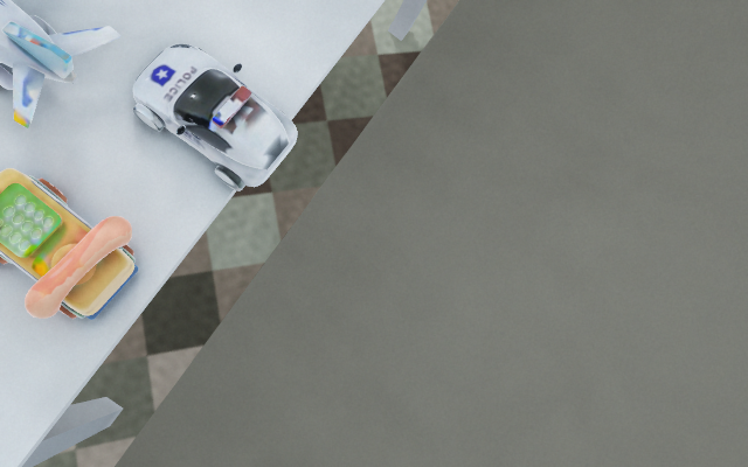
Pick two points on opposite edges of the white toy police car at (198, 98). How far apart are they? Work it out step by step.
True size ≈ 13.6 cm
Edges: (149, 62), (282, 160)
Apparent size = √((282 - 149)² + (160 - 62)²) = 165 px
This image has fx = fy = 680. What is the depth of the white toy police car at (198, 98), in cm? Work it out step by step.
Distance from the camera = focal length × true size / apparent size = 680 × 13.6 / 165 = 56.0 cm
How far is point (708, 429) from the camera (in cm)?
160.1
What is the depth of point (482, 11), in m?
1.686
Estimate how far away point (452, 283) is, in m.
1.526
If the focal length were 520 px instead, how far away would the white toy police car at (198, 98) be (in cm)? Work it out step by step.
Distance from the camera = focal length × true size / apparent size = 520 × 13.6 / 165 = 42.9 cm
